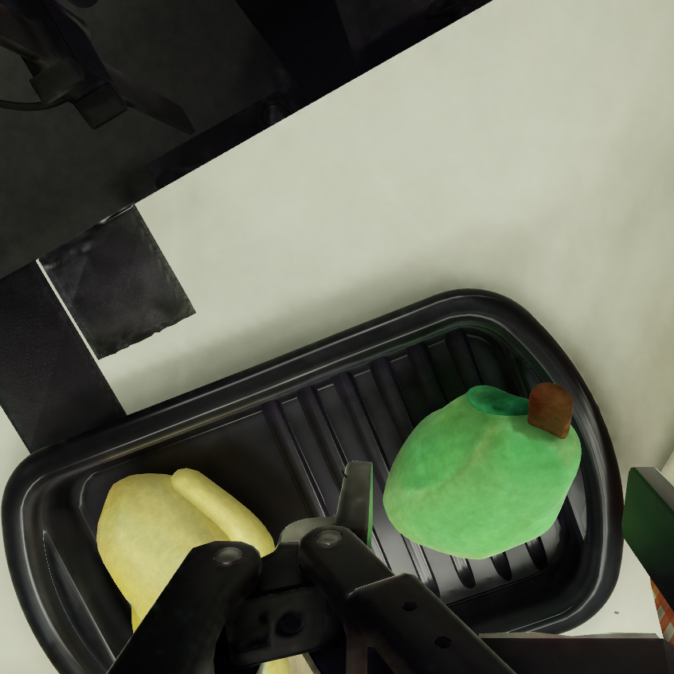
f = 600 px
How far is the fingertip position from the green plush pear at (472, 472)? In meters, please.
Roughly 0.018 m.
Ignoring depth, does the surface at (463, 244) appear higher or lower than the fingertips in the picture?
In the picture, the surface at (463, 244) appears higher than the fingertips.
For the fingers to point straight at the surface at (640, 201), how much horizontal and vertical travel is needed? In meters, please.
It needs 0.072 m right and 0.078 m up.
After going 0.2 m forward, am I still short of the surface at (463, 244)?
Nope
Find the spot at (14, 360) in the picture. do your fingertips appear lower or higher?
In the picture, the fingertips appear lower than the spot at (14, 360).
